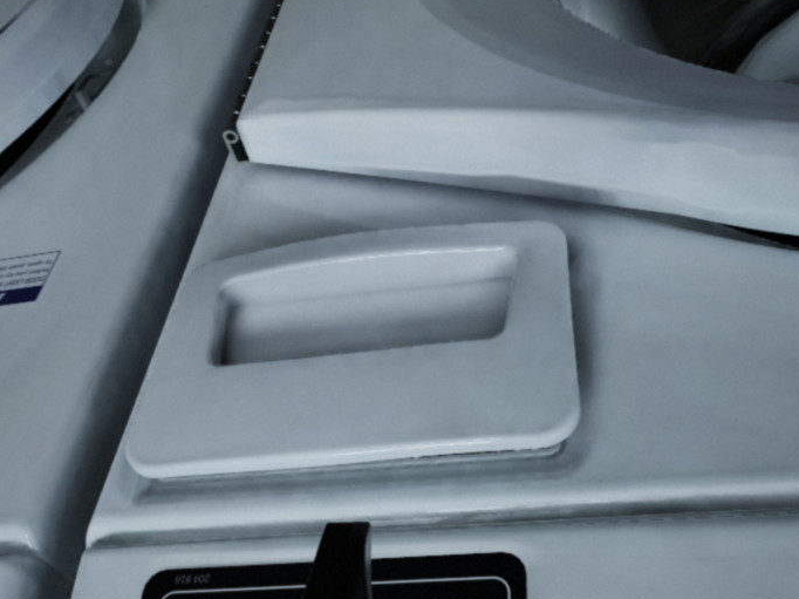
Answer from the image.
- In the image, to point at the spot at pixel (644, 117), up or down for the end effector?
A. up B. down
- A.
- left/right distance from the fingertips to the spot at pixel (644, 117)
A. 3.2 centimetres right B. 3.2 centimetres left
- A.
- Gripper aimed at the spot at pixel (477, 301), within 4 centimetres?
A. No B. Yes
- B.
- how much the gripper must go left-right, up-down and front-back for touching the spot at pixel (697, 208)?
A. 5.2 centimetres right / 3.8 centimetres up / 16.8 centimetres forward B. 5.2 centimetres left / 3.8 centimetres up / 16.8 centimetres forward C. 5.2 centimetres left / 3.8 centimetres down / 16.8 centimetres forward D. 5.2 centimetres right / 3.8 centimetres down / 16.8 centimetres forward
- A.
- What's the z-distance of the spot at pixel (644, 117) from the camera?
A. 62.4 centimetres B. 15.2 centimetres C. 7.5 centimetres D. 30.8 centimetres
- D.
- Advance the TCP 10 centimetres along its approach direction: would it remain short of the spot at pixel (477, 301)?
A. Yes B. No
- A.
